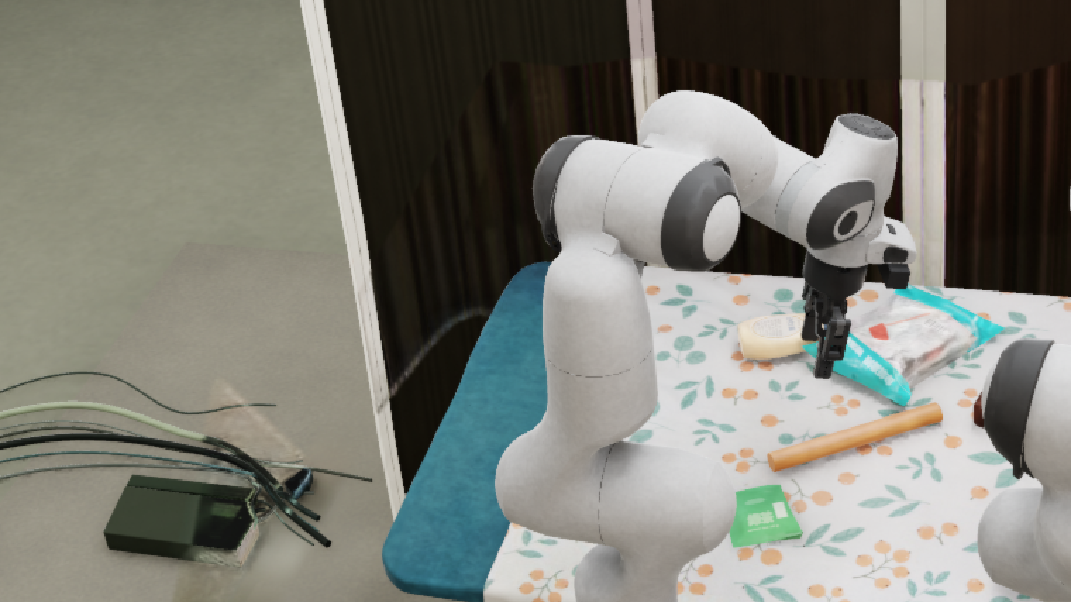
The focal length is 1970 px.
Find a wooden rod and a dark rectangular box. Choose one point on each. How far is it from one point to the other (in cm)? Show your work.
Wooden rod: pixel (795, 456), depth ≈ 255.9 cm
Dark rectangular box: pixel (148, 516), depth ≈ 368.4 cm
Gap in the image plane ≈ 106.8 cm
Depth gap = 368.4 - 255.9 = 112.5 cm
Distance = √(gap in the image plane² + depth gap²) = √(106.8² + 112.5²) = 155.1 cm
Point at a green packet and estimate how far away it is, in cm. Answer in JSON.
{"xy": [756, 518], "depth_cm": 248.4}
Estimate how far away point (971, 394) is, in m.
2.652
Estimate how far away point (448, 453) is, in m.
2.687
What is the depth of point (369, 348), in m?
3.369
